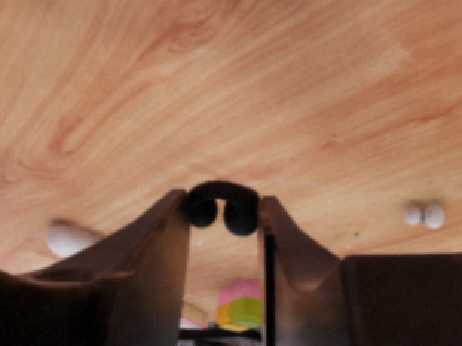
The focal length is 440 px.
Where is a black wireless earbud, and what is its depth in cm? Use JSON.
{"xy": [202, 213], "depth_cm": 14.4}
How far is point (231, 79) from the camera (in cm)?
19.7
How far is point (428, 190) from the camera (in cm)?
26.0
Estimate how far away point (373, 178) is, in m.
0.256
